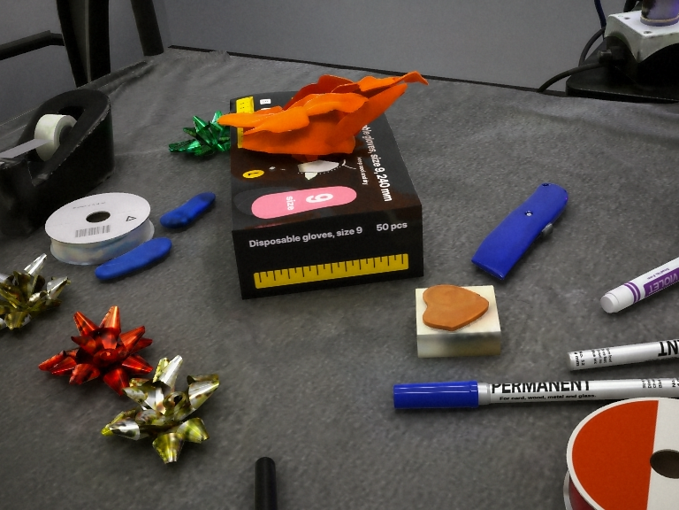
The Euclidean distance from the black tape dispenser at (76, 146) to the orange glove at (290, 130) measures 8 inches.
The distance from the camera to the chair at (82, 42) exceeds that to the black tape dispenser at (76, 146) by 28 inches.
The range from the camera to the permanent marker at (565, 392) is 20 inches.
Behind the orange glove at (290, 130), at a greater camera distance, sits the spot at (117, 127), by 11 inches.
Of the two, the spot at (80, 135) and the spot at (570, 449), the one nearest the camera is the spot at (570, 449).
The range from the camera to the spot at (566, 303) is 24 inches.
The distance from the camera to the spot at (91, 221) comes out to 29 inches.
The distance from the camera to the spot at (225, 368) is 23 inches.
